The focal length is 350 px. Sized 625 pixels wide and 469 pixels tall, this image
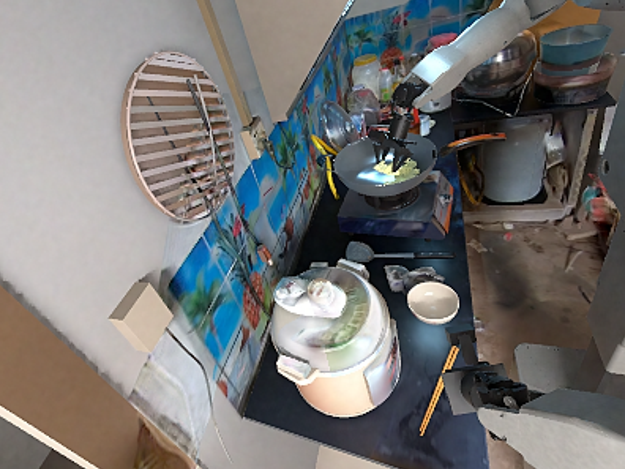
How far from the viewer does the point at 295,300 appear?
0.804m

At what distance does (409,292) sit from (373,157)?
568 mm

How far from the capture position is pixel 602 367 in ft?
3.439

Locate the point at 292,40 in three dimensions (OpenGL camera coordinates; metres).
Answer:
(-0.070, 0.531, -0.934)

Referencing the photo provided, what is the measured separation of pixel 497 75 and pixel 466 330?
61.42 inches

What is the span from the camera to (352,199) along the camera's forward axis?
1371 mm

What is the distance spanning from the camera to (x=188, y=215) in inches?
27.38

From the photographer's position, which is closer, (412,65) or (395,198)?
(395,198)

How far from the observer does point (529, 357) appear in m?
1.459

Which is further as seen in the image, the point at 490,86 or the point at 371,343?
the point at 490,86

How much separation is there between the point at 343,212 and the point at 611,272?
28.44 inches

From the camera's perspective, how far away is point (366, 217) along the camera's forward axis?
50.31 inches

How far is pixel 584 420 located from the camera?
42.9 cm

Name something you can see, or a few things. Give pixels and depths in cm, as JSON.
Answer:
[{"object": "blue tub", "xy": [573, 51], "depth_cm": 162.7}, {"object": "crumpled wrapper", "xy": [404, 285], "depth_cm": 111.9}, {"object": "round slatted rack", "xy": [139, 146], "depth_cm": 56.4}]

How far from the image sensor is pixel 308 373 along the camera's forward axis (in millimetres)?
748

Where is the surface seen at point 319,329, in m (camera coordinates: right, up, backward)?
(-0.001, -0.197, -0.771)

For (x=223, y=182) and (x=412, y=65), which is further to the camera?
(x=412, y=65)

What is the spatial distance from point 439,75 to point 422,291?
1.976 ft
